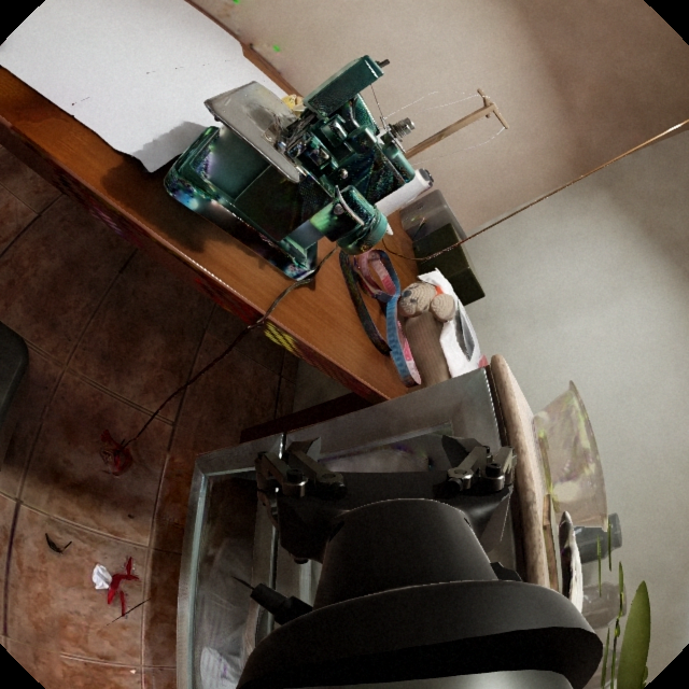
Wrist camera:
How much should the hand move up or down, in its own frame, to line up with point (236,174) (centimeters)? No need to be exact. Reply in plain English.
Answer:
The up/down move of the end effector in its own frame that lines it up with point (236,174) is 25 cm up.
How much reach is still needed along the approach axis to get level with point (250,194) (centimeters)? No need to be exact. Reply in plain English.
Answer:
The forward offset of point (250,194) from the gripper's fingertips along the gripper's pointing direction is 6 cm.
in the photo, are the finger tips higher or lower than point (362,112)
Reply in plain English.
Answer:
In the photo, the finger tips appear lower than point (362,112).
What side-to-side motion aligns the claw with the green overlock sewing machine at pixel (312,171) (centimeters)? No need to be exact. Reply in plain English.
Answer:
The lateral move that lines the hand up with the green overlock sewing machine at pixel (312,171) is 6 cm to the left.
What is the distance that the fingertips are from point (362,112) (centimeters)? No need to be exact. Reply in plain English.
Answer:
Measured from the fingertips, point (362,112) is 32 cm away.
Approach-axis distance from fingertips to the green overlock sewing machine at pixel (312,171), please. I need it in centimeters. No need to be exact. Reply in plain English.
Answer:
The green overlock sewing machine at pixel (312,171) lies ahead of the gripper tips, along the gripper axis, by 6 cm.
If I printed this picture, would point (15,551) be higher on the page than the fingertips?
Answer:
No.
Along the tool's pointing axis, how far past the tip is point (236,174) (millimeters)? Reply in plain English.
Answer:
The gripper's remaining advance to be level with point (236,174) is 52 mm.
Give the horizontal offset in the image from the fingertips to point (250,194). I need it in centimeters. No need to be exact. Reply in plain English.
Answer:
The horizontal offset in the image from the tool tip to point (250,194) is 13 cm to the left.
